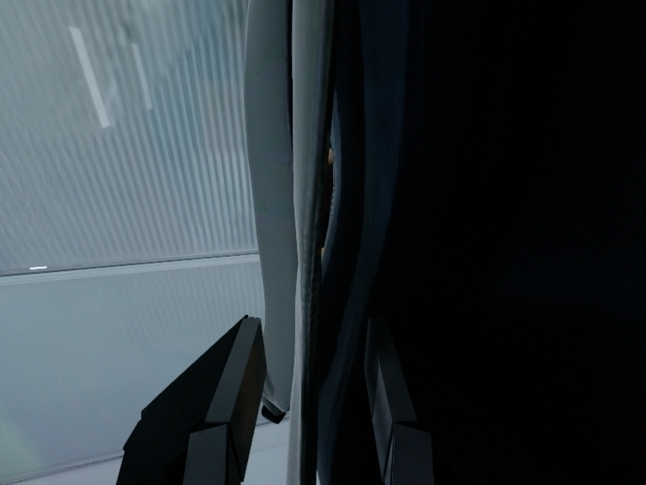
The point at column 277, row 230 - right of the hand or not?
No
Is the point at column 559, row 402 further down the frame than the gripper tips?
Yes.
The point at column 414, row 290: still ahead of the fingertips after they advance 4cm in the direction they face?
No
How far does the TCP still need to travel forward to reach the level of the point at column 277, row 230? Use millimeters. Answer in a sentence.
In the gripper's forward direction, the gap from the tips to the point at column 277, row 230 measures 96mm.
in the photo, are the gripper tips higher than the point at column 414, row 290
No.
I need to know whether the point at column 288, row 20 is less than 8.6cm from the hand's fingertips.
No
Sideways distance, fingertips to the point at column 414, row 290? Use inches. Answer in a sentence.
The lateral shift required before the jaws line up with the point at column 414, row 290 is 1.8in right.
